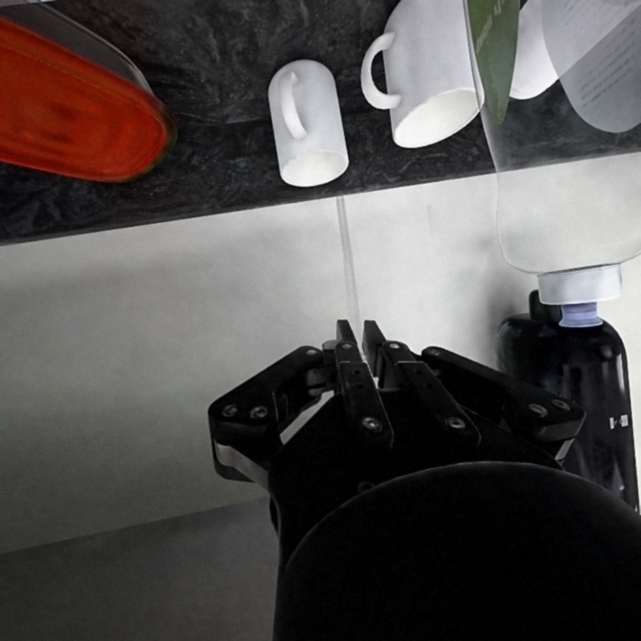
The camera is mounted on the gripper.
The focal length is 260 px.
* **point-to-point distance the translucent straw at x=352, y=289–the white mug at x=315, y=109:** 197 mm.
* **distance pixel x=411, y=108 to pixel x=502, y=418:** 251 mm.
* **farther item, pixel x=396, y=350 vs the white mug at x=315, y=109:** The white mug at x=315, y=109.
